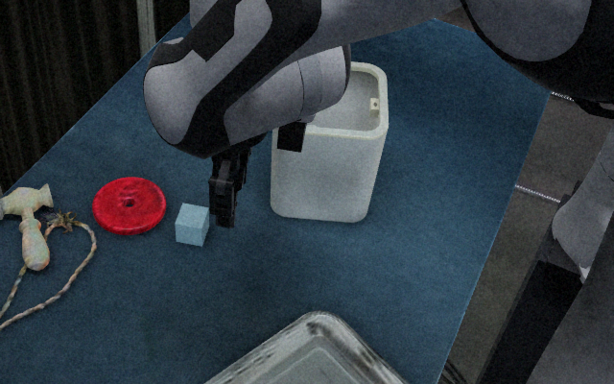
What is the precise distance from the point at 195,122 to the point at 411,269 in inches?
19.55

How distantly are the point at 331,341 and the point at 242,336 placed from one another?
0.348ft

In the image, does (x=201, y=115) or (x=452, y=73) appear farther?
(x=452, y=73)

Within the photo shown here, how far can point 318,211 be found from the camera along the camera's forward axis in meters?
1.061

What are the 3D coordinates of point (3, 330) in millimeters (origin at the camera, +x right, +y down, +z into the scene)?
(-352, 161, 925)

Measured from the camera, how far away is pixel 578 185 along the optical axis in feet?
3.733

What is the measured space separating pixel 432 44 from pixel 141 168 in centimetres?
55.7

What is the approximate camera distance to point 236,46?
1.770 feet

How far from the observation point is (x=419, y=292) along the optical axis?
1.010m

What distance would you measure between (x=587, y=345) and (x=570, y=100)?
2.120 m

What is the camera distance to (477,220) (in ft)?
3.613

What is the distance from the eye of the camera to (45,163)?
110.8 cm

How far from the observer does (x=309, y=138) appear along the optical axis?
96.0cm

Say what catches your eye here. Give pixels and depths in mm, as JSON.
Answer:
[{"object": "cord", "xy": [56, 220], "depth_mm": 1030}, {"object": "pale blue-grey cube", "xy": [192, 217], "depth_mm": 1015}, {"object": "red disc", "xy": [106, 202], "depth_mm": 1053}, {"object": "cream toy hammer", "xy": [37, 249], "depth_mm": 971}]

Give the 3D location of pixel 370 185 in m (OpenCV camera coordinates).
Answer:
(0.082, -0.008, 1.031)

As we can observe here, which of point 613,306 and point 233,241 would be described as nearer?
point 613,306

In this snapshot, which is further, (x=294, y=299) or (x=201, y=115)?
(x=294, y=299)

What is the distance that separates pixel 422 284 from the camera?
1019mm
